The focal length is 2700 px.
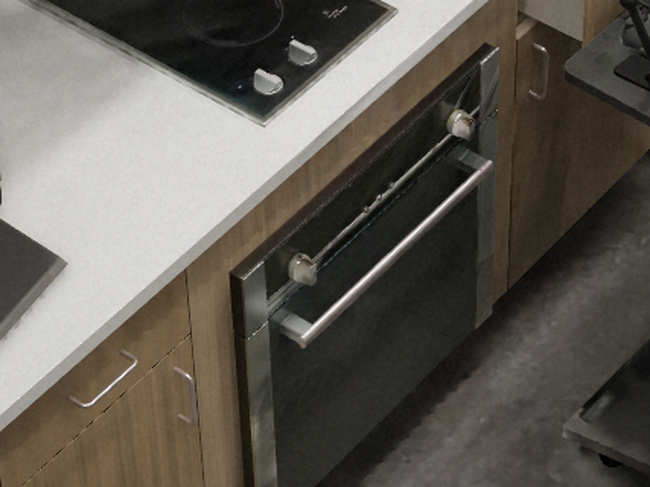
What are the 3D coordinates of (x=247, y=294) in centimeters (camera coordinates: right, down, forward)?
(-10.7, 7.0, 371.9)

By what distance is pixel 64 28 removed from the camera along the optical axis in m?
3.854

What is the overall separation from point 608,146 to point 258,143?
1.063 meters

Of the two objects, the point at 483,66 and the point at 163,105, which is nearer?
the point at 163,105

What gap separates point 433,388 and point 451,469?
0.578 ft

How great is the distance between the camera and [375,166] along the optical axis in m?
3.860

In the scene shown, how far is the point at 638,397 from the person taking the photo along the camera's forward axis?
436.8 centimetres

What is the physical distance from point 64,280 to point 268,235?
36.0 centimetres

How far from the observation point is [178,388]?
12.269 feet

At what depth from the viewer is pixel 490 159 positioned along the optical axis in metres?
4.155

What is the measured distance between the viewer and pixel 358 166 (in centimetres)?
384.4

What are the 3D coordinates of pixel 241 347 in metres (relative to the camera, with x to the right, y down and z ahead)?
(-0.118, 0.147, 3.804)

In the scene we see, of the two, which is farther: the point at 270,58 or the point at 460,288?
the point at 460,288

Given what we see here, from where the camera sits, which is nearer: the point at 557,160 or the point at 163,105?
the point at 163,105

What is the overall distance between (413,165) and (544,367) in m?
0.715

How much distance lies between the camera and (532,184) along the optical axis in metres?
4.390

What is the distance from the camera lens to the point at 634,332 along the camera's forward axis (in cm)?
459.6

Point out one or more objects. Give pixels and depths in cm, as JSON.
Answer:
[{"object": "oven door", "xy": [372, 292], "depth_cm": 403.8}]
